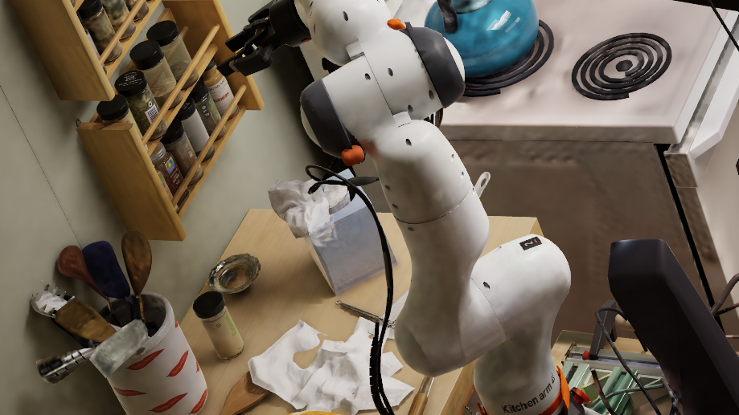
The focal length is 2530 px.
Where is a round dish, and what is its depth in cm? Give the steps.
Position in the image: (248, 268)
Opposite edges: (209, 286), (258, 262)
Apparent span = √((258 − 209)² + (286 − 262)²) = 55 px
Real span ≈ 9.0 cm
Distance = focal length × real span / apparent span = 2530 × 9.0 / 55 = 414.0 cm
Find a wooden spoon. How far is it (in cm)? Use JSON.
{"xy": [132, 257], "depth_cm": 385.6}
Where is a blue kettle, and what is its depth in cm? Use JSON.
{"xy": [493, 47], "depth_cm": 425.1}
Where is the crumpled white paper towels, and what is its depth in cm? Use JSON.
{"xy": [312, 390], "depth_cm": 383.3}
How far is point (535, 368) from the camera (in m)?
3.38
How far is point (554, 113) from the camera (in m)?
4.17
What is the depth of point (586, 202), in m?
4.24
